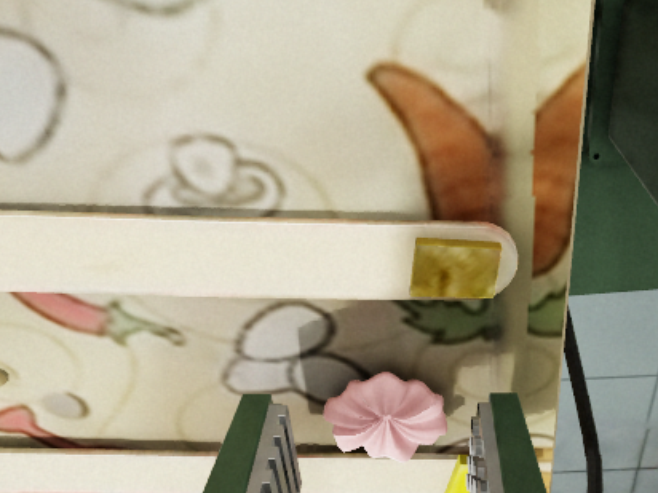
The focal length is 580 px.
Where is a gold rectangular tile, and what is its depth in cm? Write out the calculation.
Pixel: (481, 259)
Opposite edges: (412, 266), (498, 271)
Size in pixels = √((498 - 412)² + (271 - 266)²) = 86 px
Actual size ≈ 1.3 cm
Depth = focal length × actual size / size in pixels = 580 × 1.3 / 86 = 8.8 cm
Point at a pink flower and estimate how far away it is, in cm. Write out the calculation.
Pixel: (395, 406)
Opposite edges: (325, 405), (447, 426)
Size in pixels = √((447 - 325)² + (426 - 405)²) = 124 px
Actual size ≈ 2.4 cm
Depth = focal length × actual size / size in pixels = 580 × 2.4 / 124 = 11.2 cm
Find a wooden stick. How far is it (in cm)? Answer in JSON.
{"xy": [43, 238], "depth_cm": 8.9}
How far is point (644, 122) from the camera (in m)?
0.471
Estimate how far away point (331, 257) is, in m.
0.091
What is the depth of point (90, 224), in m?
0.088
